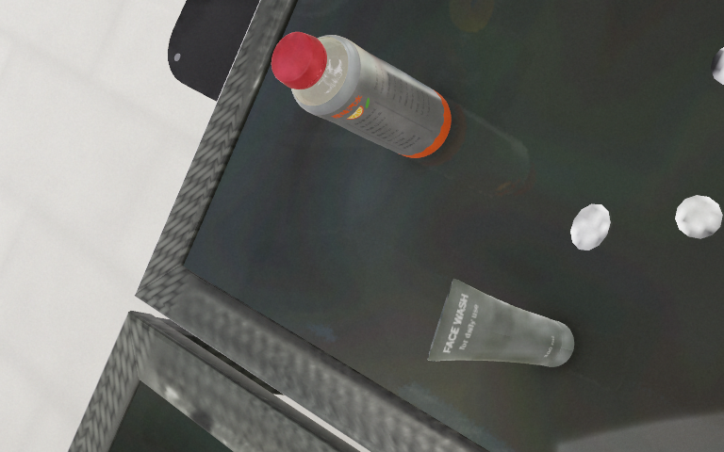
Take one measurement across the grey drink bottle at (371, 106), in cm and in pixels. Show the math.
True size: about 5.8 cm
Opposite edges: (358, 134), (392, 66)
Size in pixels = sqrt((392 - 358)^2 + (134 - 66)^2) = 76 px
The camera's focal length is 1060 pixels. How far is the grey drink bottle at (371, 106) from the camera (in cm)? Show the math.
Distance from the camera = focal length * true size / size in pixels = 1060 * 5.8 / 76 = 80.9 cm
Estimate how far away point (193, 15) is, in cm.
158.7
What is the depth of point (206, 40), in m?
1.561
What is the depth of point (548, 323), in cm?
73.1
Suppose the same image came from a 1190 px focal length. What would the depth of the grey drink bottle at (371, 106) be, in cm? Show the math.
Distance from the camera = focal length * true size / size in pixels = 1190 * 5.8 / 76 = 90.8 cm
